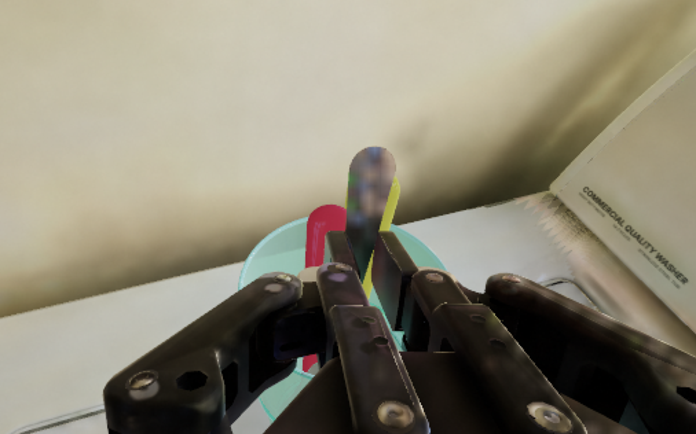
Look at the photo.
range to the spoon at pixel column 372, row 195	159 mm.
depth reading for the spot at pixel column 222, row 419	79 mm.
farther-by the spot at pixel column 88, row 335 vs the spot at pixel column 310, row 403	206 mm.
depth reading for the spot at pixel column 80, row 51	242 mm.
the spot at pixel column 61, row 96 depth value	253 mm.
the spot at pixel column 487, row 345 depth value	94 mm.
